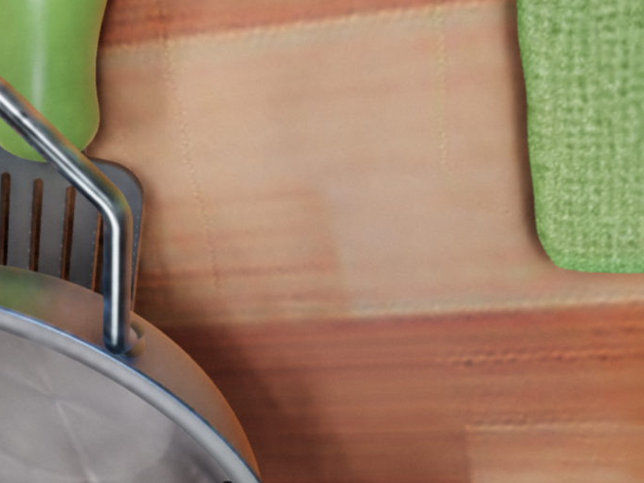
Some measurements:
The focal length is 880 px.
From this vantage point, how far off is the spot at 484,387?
0.178 metres
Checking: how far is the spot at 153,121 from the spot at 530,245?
0.071 metres
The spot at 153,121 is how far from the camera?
0.157 metres
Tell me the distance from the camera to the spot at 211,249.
0.170 metres
